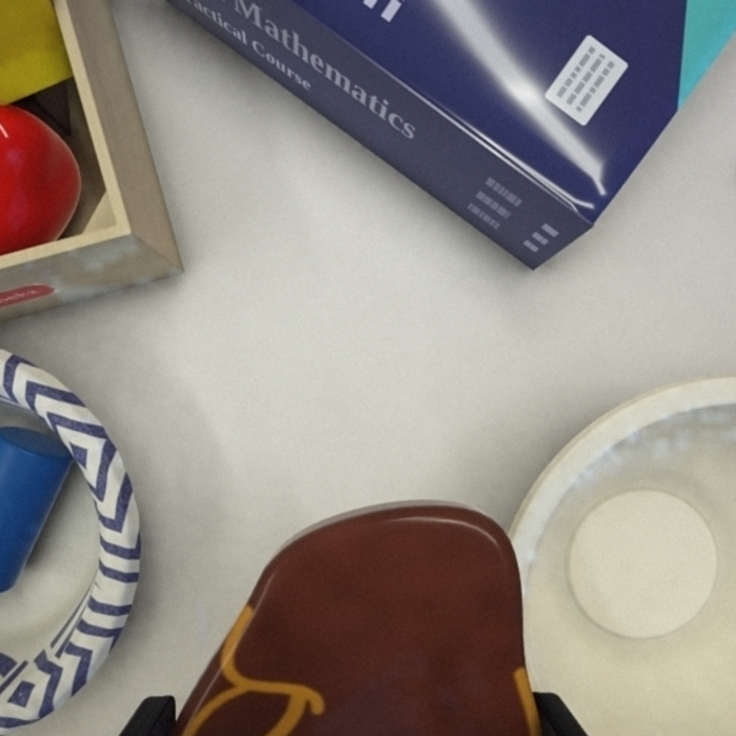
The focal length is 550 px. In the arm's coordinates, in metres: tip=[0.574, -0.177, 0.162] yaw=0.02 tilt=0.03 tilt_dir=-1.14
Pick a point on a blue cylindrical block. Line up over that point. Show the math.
Blue cylindrical block: at (6, 480)
Spot straight below the gripper: (344, 565)
Offset right in the image ≈ -0.123 m
Offset up in the image ≈ 0.041 m
Image right, in the arm's axes = (cos(yaw), sin(yaw)) = (cos(0.02), sin(0.02)) = (1.000, 0.020)
Image up, in the arm's axes = (-sin(yaw), cos(yaw)) = (-0.020, 1.000)
Move = offset right × image right + offset up × image up = -0.123 × (1.000, 0.020) + 0.041 × (-0.020, 1.000) = (-0.124, 0.039) m
Target = tip + move = (0.574, -0.177) + (-0.124, 0.039) = (0.450, -0.138) m
Length of the move = √((-0.124)² + 0.039²) = 0.130 m
Lined up already (within 0.02 m)? 0.130 ≥ 0.02, so no
